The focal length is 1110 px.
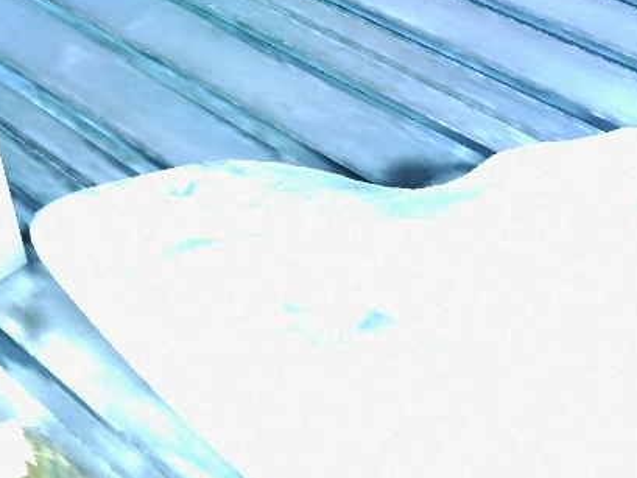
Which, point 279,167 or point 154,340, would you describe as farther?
point 279,167

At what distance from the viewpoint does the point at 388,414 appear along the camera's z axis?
10.54 inches

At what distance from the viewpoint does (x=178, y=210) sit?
31.4cm

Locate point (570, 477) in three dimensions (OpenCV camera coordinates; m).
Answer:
(0.058, 0.054, 0.258)

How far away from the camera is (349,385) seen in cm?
27.2

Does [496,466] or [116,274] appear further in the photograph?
[116,274]

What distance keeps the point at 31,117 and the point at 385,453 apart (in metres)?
0.19

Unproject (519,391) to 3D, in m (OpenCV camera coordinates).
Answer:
(0.049, 0.038, 0.277)

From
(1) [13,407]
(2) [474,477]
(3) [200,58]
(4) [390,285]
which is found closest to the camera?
(2) [474,477]

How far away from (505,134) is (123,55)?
0.15m

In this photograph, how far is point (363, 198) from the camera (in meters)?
0.33

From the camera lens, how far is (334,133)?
374 mm

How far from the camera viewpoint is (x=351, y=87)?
0.41 meters

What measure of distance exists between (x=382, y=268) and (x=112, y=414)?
3.33 inches

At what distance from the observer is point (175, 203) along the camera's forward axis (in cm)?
32.0

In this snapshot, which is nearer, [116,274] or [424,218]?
[116,274]

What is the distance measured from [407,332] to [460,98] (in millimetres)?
128

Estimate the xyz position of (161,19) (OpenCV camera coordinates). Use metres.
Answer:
(-0.061, -0.085, 0.428)

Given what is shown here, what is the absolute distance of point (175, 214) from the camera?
0.31 meters

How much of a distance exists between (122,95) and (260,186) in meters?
0.08

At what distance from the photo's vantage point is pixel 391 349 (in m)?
0.28

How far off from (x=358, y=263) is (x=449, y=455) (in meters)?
0.07

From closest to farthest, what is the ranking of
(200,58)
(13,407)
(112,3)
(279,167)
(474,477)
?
(474,477) < (13,407) < (279,167) < (200,58) < (112,3)
